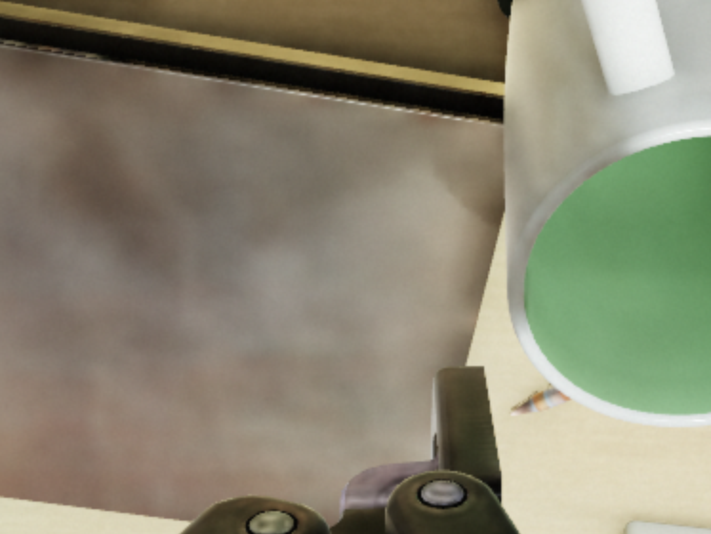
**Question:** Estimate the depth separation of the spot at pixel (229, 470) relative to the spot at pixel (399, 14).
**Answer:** 104 millimetres

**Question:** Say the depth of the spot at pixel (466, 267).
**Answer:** 426 millimetres

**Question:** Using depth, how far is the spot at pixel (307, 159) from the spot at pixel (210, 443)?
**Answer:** 147 millimetres

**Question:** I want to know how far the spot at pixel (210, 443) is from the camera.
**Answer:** 488 millimetres

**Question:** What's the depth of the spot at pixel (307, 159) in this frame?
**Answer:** 403 millimetres

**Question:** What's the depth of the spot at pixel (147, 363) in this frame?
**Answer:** 464 millimetres

